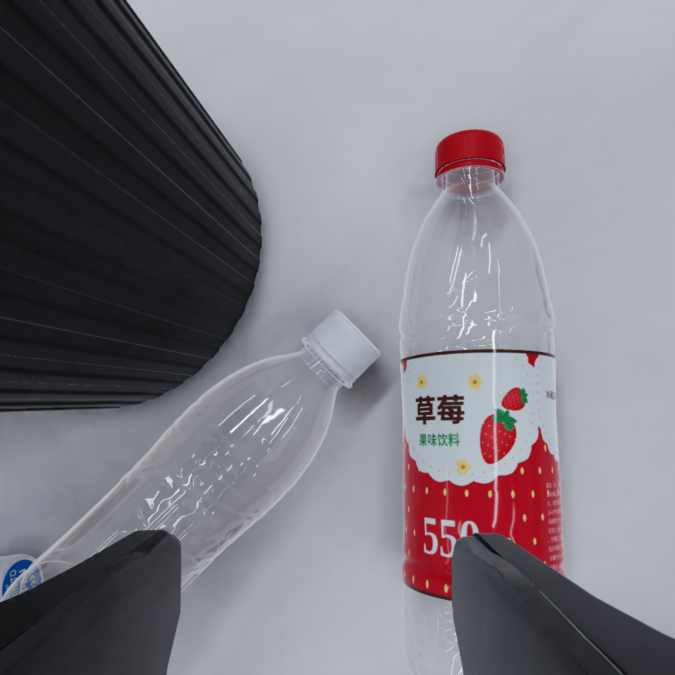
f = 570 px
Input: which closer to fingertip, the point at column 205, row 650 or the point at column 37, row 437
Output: Between the point at column 205, row 650 and the point at column 37, row 437, my fingertips are closest to the point at column 205, row 650.
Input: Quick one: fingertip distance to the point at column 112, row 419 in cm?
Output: From the fingertips, the distance to the point at column 112, row 419 comes to 27.6cm.
